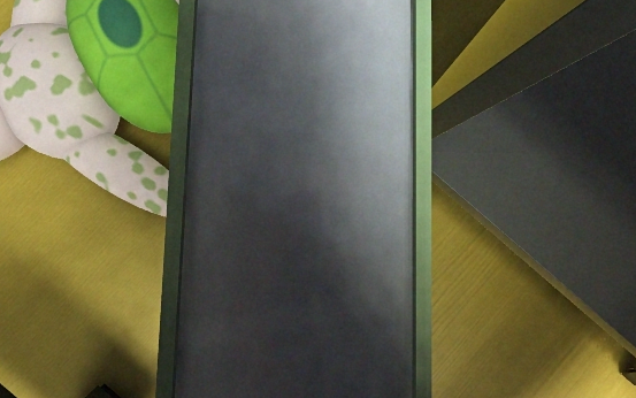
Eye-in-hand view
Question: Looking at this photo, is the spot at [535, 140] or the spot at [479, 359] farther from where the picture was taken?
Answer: The spot at [479, 359].

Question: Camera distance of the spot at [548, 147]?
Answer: Roughly 32.4 cm.

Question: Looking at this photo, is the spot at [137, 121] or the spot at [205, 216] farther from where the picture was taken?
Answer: The spot at [137, 121].

